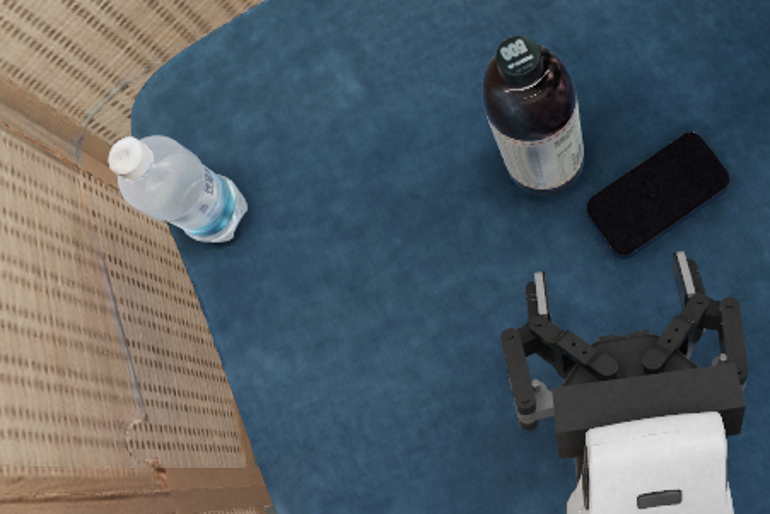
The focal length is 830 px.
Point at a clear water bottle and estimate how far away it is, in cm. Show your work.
Pixel: (166, 185)
Endpoints: (167, 221), (201, 162)
Size in pixels = sqrt((201 - 167)**2 + (221 - 162)**2) = 68 px
Actual size ~ 5.4 cm
Depth = focal length * actual size / size in pixels = 830 * 5.4 / 68 = 65.9 cm
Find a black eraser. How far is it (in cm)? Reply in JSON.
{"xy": [625, 231], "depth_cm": 59.6}
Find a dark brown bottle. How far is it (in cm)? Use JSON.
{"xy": [554, 134], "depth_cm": 52.2}
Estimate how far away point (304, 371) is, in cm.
68.9
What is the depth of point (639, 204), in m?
0.596
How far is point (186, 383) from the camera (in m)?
1.272
